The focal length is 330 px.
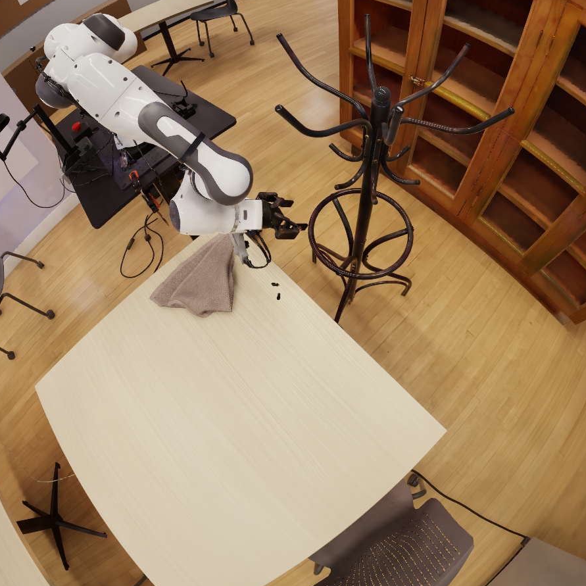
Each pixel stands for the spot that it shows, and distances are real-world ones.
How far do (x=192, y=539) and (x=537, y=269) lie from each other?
1.796 metres

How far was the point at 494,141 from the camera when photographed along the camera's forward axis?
3.421 ft

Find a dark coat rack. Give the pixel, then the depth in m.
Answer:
(381, 110), 0.527 m

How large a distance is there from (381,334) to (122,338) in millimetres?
1135

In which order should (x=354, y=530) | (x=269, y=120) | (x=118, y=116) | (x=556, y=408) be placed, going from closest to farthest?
(x=118, y=116)
(x=354, y=530)
(x=556, y=408)
(x=269, y=120)

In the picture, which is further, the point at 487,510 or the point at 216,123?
the point at 487,510

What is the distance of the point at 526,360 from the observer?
1370mm

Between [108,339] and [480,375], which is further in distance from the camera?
[480,375]

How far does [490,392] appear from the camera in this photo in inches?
52.89

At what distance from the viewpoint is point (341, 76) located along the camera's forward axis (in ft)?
4.704

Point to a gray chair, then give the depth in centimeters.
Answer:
(368,525), 87.3 centimeters

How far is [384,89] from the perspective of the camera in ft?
1.614

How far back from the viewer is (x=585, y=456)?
3.630 feet

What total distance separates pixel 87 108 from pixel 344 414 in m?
0.858

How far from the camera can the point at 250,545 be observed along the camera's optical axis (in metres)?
0.645

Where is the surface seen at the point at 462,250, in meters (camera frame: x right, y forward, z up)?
(0.943, 1.635, 0.230)

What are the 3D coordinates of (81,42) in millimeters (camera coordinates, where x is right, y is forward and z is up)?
(-392, 378, 452)

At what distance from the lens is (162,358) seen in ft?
2.787

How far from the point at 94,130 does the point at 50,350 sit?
5.636 feet
